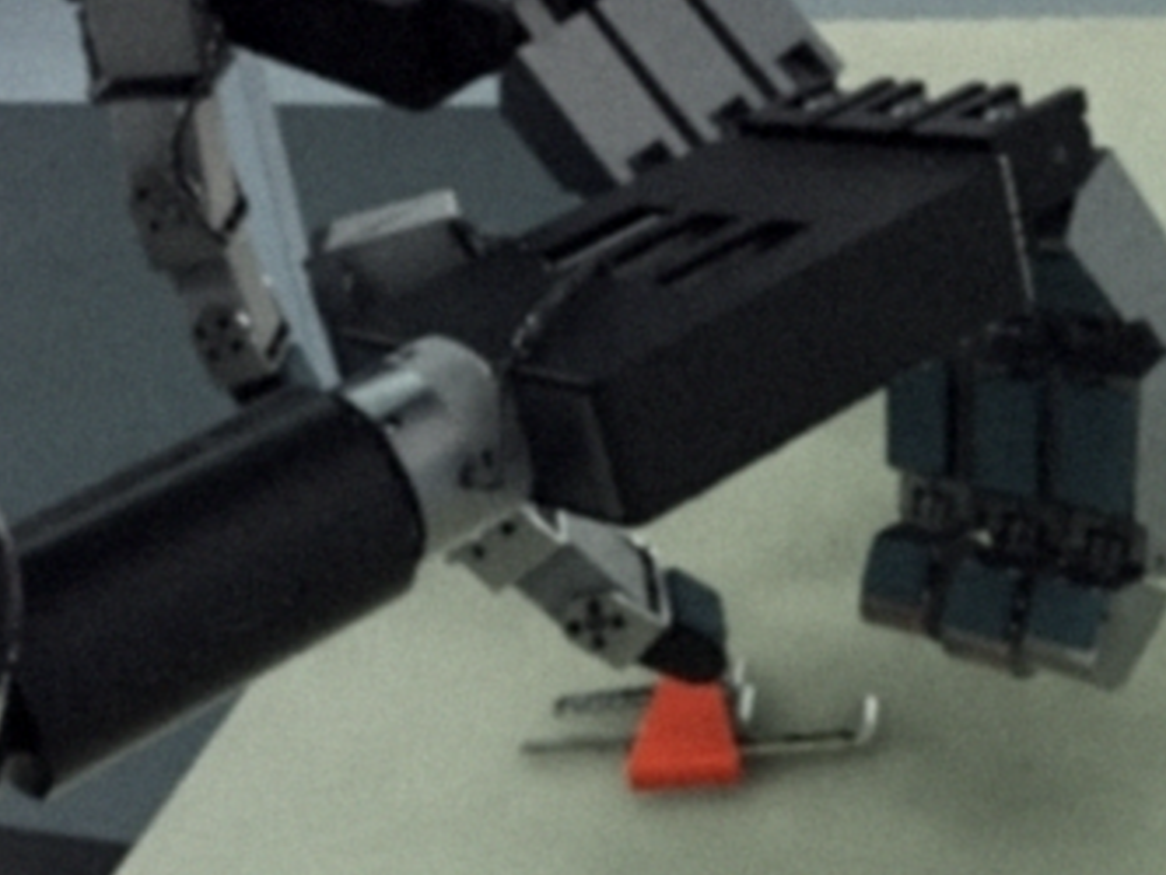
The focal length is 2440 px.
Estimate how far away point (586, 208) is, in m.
0.59
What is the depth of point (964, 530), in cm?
65.2
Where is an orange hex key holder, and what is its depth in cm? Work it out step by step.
Position in the image: (681, 712)
Endpoints: (638, 735), (727, 727)
Size in the image = sqrt((727 - 638)**2 + (735 - 727)**2) = 89 px
Real size ~ 2.5 cm
Distance from the camera = focal length * real size / size in the image = 2440 * 2.5 / 89 = 68.5 cm
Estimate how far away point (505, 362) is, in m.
0.50
